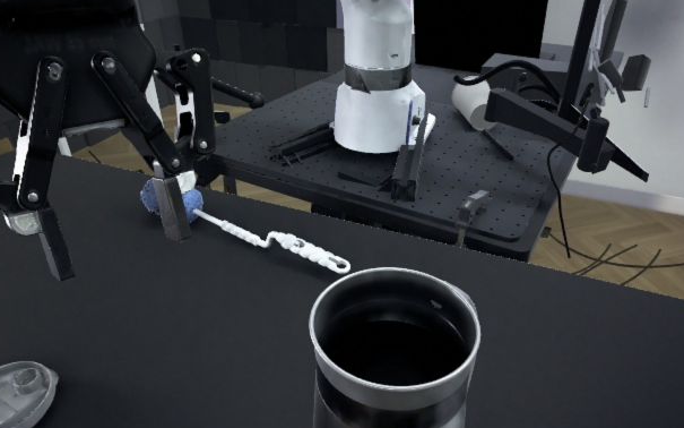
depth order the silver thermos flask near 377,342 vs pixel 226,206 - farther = pixel 226,206
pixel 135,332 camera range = 55 cm
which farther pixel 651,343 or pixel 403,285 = pixel 651,343
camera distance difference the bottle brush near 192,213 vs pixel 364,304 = 43 cm
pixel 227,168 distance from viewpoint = 92 cm
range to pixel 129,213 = 77 cm
